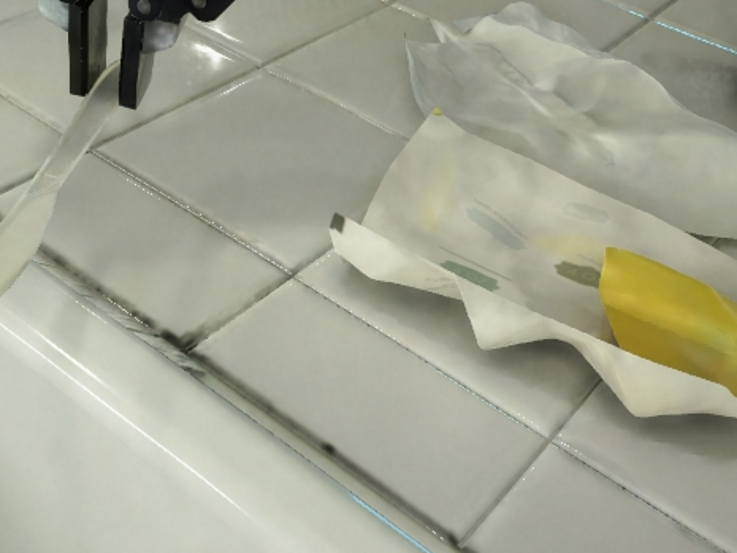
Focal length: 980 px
**Figure out whether the plastic utensil @ [7, 257] or the off-white wrapper @ [511, 290] is nearer the camera.**
plastic utensil

**Which one's nearer, the spot at pixel [301, 59] or the spot at pixel [715, 335]?**
spot at pixel [715, 335]

**How far is the off-white wrapper @ [511, 290] located from the plastic utensil @ [7, 257] (centimetres)? Leave out the unit.**
18.6

**Where along the depth axis is the spot at pixel [366, 56], counting from the camera (centimetres)? Leave out the unit.**
50.2

**Which has the lower depth value, the spot at pixel [576, 173] or the spot at pixel [531, 498]?**
spot at pixel [531, 498]

**What's the camera's distance to the spot at pixel [490, 167] (centimetres)? Leave out the unit.**
40.8

**From the camera, how far is the spot at pixel [511, 165] (centimetres)? Leave out the unit.**
40.9

**Compute the norm of the vector from the spot at pixel [301, 59] to the spot at pixel [511, 165]. Use centimetres. Leave out the unit.**
13.8

